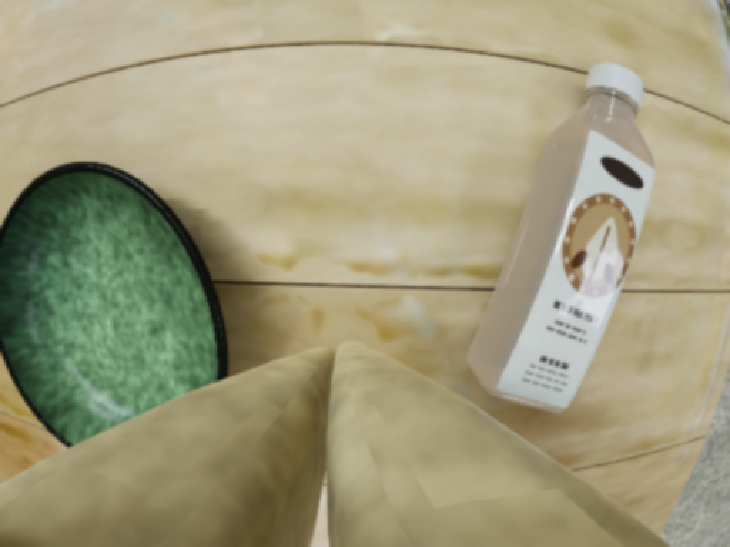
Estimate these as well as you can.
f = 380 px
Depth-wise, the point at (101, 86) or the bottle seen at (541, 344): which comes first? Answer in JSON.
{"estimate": "bottle seen at (541, 344)"}
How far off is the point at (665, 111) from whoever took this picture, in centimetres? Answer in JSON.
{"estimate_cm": 20.5}
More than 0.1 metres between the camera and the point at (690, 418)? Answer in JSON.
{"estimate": true}
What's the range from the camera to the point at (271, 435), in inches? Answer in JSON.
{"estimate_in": 1.9}
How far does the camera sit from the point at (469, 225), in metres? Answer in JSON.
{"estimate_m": 0.220}
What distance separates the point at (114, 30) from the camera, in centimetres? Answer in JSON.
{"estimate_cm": 19.7}
